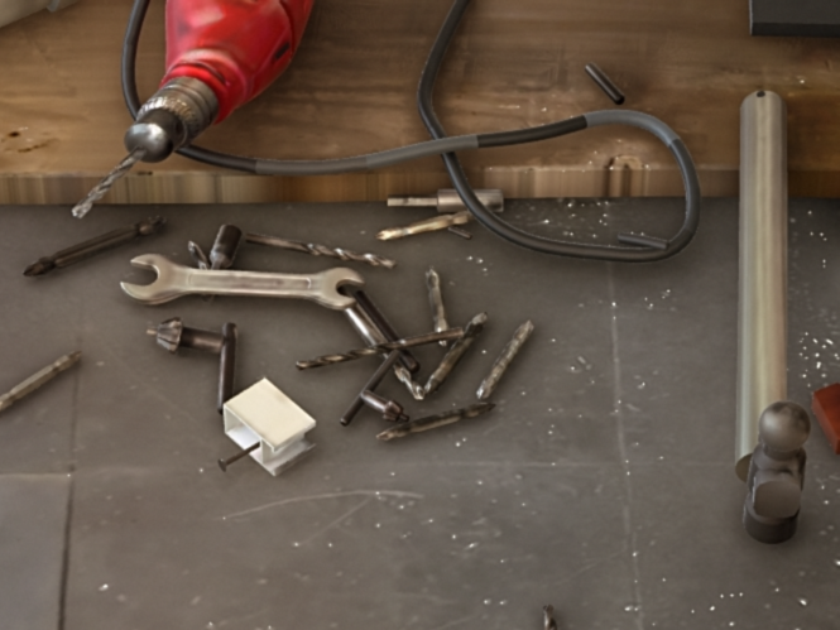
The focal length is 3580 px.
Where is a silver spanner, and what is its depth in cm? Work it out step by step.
Location: (327, 296)
Endpoints: (156, 279), (366, 284)
Apparent span = √((366 − 156)² + (284 − 279)²) = 210 px
Actual span ≈ 11.7 cm
Distance from the camera = focal length × actual span / apparent span = 3580 × 11.7 / 210 = 199.5 cm
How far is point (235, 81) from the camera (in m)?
2.020
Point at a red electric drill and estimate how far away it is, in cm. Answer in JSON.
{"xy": [196, 81], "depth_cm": 200.8}
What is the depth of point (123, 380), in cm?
195.9
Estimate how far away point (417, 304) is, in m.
1.994
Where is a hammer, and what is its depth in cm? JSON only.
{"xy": [764, 369], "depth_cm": 188.9}
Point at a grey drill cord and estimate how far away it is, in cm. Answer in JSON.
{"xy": [322, 168], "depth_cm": 202.2}
